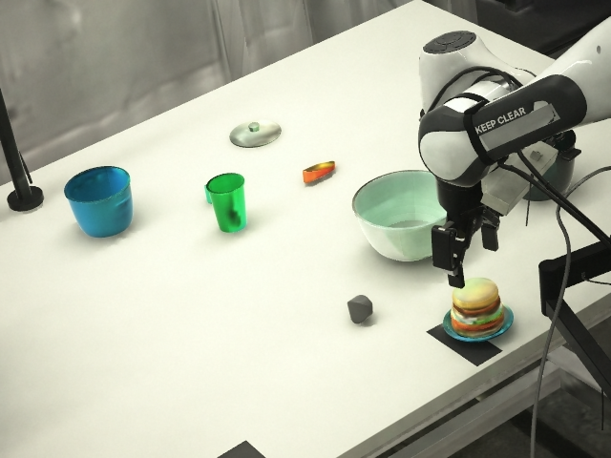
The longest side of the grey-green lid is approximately 0.1 metres.
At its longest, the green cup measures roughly 0.1 metres.
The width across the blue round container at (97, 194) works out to 0.1 metres.
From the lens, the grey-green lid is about 2.6 metres away.
